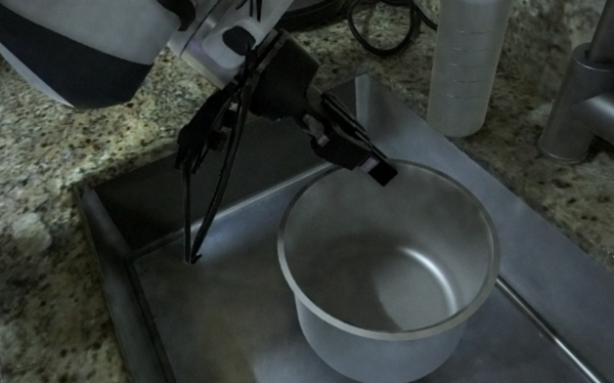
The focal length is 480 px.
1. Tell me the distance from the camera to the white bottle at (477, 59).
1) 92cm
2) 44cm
2
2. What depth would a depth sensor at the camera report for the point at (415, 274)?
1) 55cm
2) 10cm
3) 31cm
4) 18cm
1
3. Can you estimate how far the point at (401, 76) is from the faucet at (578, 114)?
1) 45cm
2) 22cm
2
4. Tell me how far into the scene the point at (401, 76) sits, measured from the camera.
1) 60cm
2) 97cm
1
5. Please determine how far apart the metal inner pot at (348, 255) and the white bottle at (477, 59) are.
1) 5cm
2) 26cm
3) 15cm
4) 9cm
2
